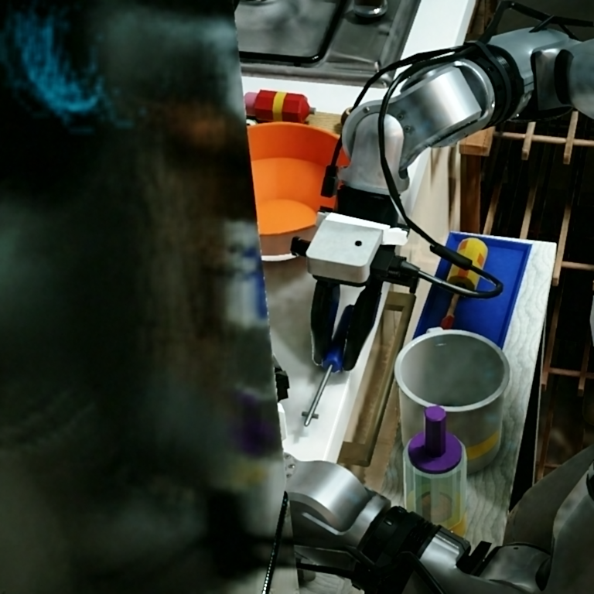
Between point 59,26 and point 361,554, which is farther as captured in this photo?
point 361,554

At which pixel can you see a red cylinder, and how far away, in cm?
(293, 102), 134.0 cm

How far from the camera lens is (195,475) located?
0.615m

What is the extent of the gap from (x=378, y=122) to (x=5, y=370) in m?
0.631

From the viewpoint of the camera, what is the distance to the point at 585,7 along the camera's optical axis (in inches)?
61.09

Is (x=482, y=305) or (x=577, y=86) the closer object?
(x=577, y=86)

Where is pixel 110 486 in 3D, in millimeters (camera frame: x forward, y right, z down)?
(507, -66, 68)

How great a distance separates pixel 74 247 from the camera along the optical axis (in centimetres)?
44.7

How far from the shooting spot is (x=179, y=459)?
58.8cm

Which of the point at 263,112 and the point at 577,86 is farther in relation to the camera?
the point at 263,112

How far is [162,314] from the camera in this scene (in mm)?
544

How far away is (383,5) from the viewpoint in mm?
1464

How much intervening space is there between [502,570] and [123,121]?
0.500 metres

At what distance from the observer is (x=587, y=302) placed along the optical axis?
2.070 meters

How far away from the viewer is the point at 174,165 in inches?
21.30

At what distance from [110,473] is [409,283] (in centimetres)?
59.2

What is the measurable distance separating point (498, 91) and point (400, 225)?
0.126 metres

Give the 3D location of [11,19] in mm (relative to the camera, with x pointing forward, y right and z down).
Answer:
(384, -77, -75)

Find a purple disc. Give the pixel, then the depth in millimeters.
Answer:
[428, 450], 1044 millimeters
